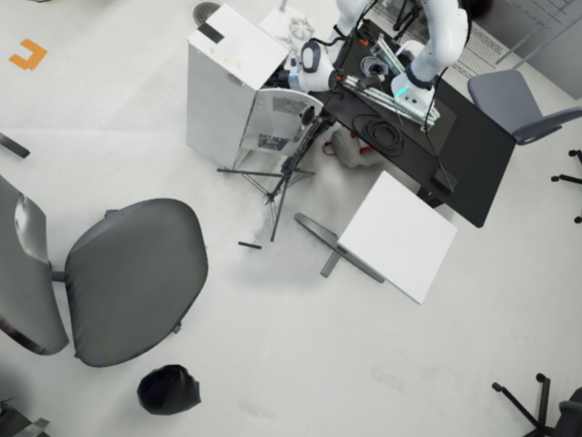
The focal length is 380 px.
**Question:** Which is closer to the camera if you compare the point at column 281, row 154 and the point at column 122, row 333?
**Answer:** point at column 122, row 333

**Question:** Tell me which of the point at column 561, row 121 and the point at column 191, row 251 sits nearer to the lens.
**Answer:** point at column 191, row 251

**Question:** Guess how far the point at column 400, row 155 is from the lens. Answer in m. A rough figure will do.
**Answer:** 1.7

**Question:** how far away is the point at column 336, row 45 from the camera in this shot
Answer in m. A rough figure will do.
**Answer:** 1.4

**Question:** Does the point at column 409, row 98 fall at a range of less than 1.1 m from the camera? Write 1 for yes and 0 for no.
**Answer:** 0

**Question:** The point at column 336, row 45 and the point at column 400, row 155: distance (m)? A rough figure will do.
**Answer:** 0.5

